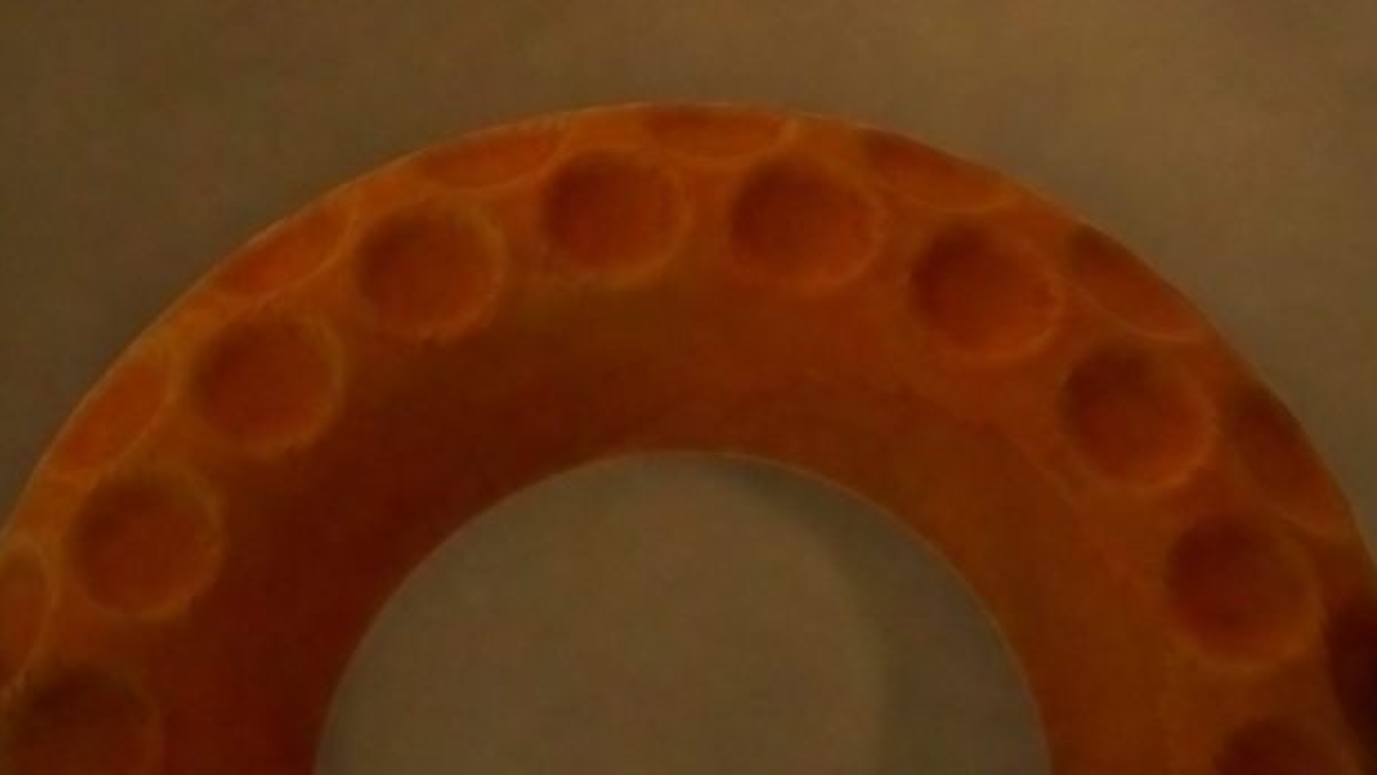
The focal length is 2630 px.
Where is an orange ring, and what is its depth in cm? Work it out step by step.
Position in the image: (842, 363)
Edge pixels: (54, 439), (1312, 439)
Apparent size = 1312 − 54 = 1258 px
Real size ≈ 7.6 cm
Distance from the camera = focal length × real size / apparent size = 2630 × 7.6 / 1258 = 15.9 cm
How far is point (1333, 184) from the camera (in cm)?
23.7
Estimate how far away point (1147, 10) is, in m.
0.239
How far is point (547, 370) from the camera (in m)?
0.159
